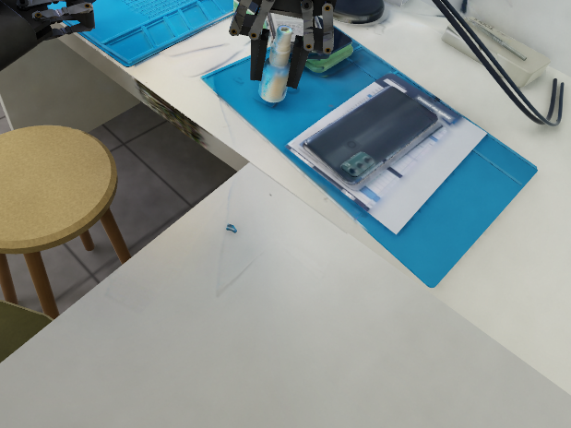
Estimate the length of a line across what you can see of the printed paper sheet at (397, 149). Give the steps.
Actual size ≈ 14.7 cm
Endpoints: (341, 104), (440, 183)
Apparent size = √((440 − 341)² + (183 − 104)²) = 127 px
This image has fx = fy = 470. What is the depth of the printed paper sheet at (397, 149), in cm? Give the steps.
Distance = focal length × actual size / apparent size = 470 × 14.7 / 127 = 54.4 cm
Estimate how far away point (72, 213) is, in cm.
73.8
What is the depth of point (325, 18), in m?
0.45
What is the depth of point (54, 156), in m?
0.81
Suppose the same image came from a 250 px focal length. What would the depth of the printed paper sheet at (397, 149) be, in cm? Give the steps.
Distance = focal length × actual size / apparent size = 250 × 14.7 / 127 = 28.9 cm
